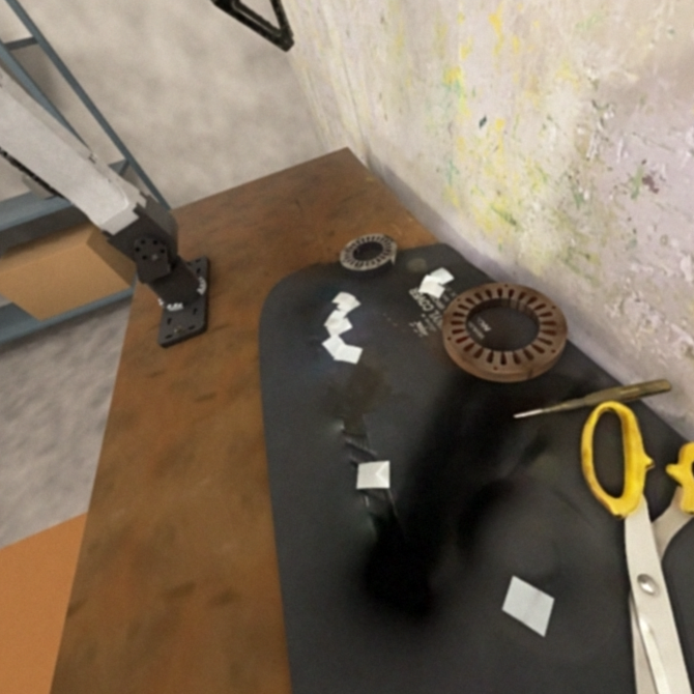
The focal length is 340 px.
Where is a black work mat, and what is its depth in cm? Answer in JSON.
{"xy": [403, 681], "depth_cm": 21.8}
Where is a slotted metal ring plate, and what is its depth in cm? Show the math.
Location: (376, 270)
Endpoints: (341, 265), (396, 247)
Apparent size = √((396 − 341)² + (265 − 247)²) = 58 px
Physical size ≈ 8.5 cm
Depth = focal length × physical size ÷ apparent size = 340 × 8.5 ÷ 58 = 49.8 cm
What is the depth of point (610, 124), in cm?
26.4
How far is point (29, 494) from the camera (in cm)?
121.4
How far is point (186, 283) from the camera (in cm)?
51.3
